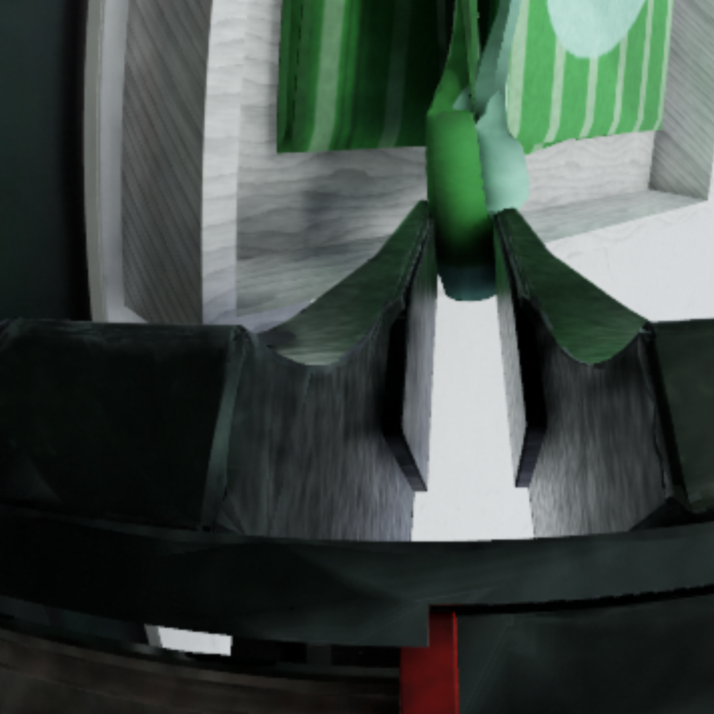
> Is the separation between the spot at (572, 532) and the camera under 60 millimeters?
no
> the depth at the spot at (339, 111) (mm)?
It's roughly 180 millimeters from the lens.
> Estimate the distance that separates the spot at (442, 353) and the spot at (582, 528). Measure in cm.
About 20.3 centimeters, straight-line.
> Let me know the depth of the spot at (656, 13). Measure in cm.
Roughly 26.5 centimeters.
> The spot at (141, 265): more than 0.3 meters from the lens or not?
no
